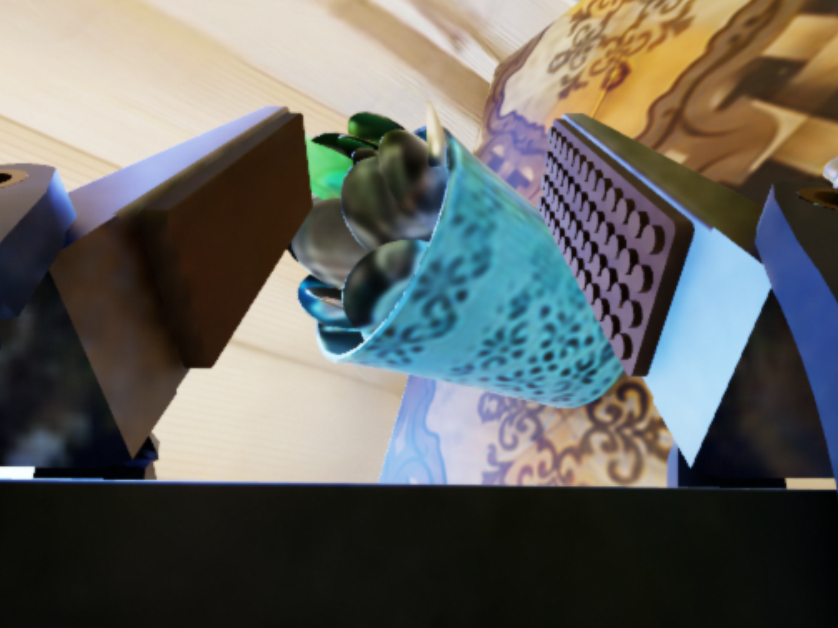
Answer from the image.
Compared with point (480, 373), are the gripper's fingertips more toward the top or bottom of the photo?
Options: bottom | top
top
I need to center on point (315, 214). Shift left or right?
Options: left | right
left
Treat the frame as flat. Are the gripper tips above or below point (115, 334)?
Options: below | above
above
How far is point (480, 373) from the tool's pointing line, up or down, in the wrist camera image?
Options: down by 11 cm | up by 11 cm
down by 11 cm
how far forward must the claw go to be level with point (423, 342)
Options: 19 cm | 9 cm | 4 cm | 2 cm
4 cm
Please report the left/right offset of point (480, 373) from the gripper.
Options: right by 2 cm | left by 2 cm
right by 2 cm
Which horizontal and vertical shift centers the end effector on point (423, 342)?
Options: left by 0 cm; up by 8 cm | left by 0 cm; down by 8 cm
left by 0 cm; down by 8 cm
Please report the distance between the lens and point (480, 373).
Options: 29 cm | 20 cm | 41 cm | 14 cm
20 cm
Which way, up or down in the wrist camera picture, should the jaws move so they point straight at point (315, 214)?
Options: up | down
down
